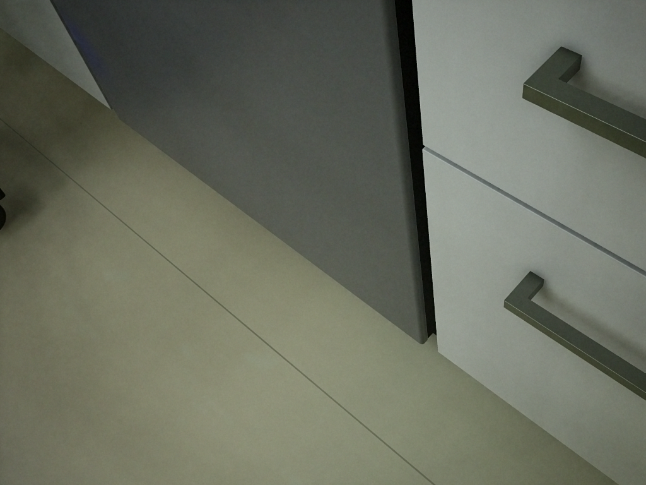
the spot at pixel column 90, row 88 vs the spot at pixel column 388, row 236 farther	spot at pixel column 90, row 88
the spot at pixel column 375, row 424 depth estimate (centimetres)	86.7
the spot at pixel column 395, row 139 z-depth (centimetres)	53.7
